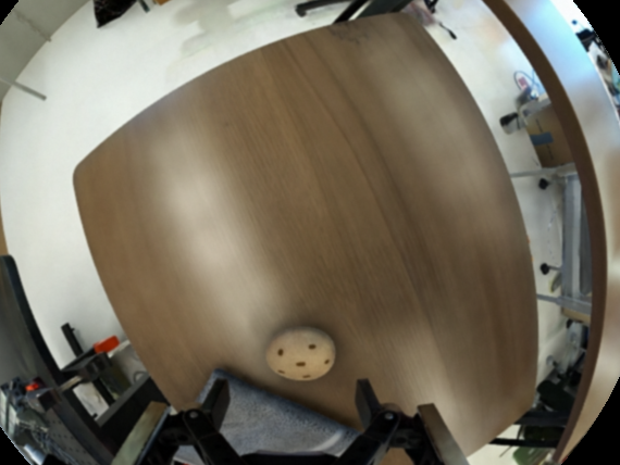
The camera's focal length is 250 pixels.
How far from the camera would you say the tan spotted toy @ (292,356) is in millimeters? 167 mm
In this picture, how far from the camera is the surface at (396,11) in millimeters? 195 mm
which is nearer, the surface at (571,181) or the surface at (385,297) the surface at (385,297)
How distant is the tan spotted toy @ (292,356) from the surface at (202,313) in millimeters? 89 mm
Report the depth value at the surface at (119,227). Give it in millimeters. 190 mm
